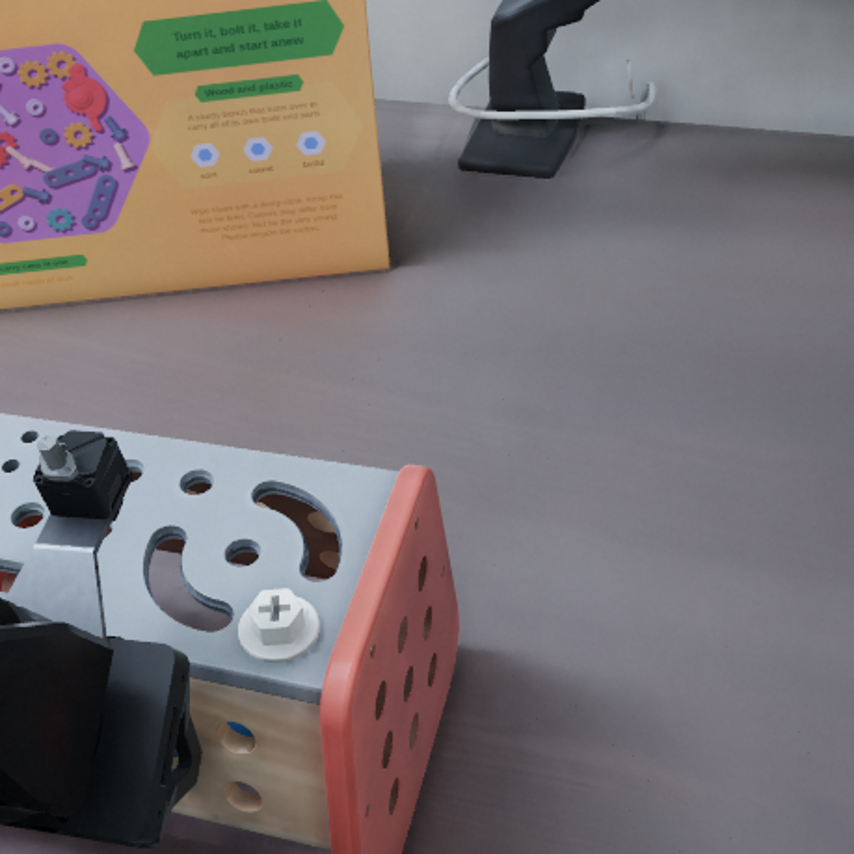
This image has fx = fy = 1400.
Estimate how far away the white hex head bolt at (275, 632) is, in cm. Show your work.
Actual size ≈ 2.9 cm
Edges: (258, 659), (299, 597)
Size in the image = sqrt((299 - 258)^2 + (659 - 597)^2) = 74 px
Distance = focal length * actual size / size in the image = 1400 * 2.9 / 74 = 54.9 cm
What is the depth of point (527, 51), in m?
1.053
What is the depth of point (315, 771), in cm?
56.5
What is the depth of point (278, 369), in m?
0.936
